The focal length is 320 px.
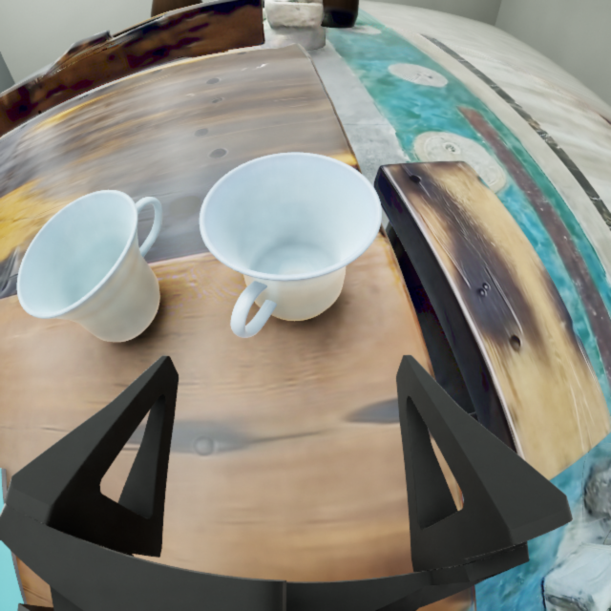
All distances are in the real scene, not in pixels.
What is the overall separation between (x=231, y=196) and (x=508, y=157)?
1.884 m

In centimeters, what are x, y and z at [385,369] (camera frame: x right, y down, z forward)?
(4.8, 3.9, 18.3)

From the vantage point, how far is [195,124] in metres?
0.313

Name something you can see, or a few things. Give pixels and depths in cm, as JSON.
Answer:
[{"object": "white cup", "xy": [299, 268], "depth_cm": 21.2}]

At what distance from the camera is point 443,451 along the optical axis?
0.073 meters

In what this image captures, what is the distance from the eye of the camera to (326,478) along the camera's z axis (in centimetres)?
15.4

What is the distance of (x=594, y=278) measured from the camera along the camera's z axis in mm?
1026

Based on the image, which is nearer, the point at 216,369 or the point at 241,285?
the point at 216,369

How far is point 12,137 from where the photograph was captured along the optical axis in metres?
0.355

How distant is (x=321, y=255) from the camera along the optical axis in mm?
210

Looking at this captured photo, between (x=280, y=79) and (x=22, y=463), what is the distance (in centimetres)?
50.8

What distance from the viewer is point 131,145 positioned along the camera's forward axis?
1.001 feet

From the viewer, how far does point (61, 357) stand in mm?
188

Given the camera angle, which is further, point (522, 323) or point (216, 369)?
point (522, 323)

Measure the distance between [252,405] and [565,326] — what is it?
2.249 ft

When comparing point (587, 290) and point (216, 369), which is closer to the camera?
point (216, 369)

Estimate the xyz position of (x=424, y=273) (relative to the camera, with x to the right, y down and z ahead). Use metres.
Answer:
(0.259, -0.070, 0.653)

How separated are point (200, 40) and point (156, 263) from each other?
39.61 inches
